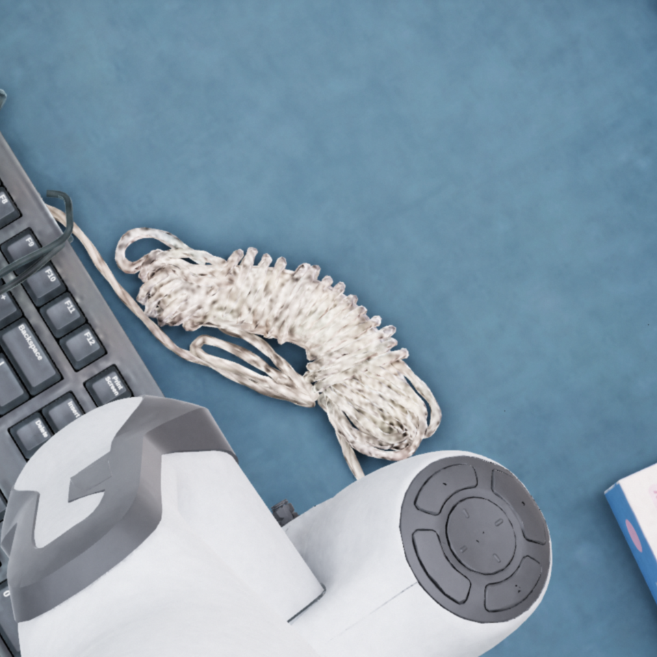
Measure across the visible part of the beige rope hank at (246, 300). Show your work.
Physical span ≈ 18.7 cm
Edges: (133, 229), (439, 422)
Apparent span = sqrt((439 - 133)^2 + (422 - 229)^2) = 362 px
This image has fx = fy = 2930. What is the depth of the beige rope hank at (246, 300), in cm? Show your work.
Distance = focal length * physical span / apparent span = 2930 * 18.7 / 362 = 151.4 cm
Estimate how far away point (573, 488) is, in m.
1.51
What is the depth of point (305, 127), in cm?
153.6
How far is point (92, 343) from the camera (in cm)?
147.6
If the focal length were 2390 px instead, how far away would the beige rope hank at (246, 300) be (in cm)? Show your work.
Distance = focal length * physical span / apparent span = 2390 * 18.7 / 362 = 123.5 cm
